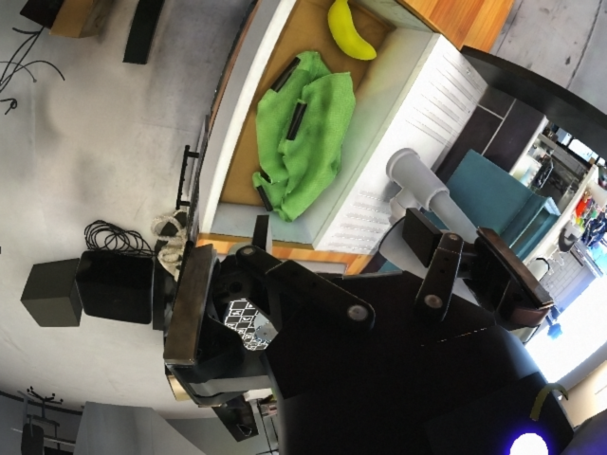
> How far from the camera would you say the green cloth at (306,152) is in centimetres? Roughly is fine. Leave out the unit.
34
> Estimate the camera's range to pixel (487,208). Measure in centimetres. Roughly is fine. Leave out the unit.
23
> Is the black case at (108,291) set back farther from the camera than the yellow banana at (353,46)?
yes
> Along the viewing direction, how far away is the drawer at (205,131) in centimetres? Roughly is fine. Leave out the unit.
58
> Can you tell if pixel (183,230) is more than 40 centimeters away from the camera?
yes
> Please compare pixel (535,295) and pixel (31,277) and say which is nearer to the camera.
pixel (535,295)
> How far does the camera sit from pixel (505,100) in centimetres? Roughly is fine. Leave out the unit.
23
